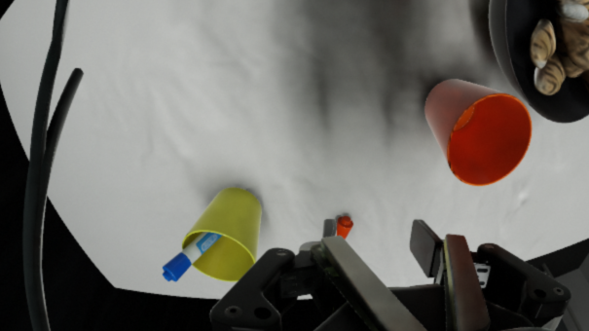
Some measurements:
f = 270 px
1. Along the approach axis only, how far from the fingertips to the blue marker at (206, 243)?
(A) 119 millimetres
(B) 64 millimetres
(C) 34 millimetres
(B) 64 millimetres
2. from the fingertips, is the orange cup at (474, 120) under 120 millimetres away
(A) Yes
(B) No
(B) No
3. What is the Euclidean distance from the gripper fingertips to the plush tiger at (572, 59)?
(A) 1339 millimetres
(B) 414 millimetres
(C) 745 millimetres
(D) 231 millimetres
(D) 231 millimetres
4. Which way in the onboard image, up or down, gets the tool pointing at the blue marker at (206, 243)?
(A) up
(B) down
(B) down
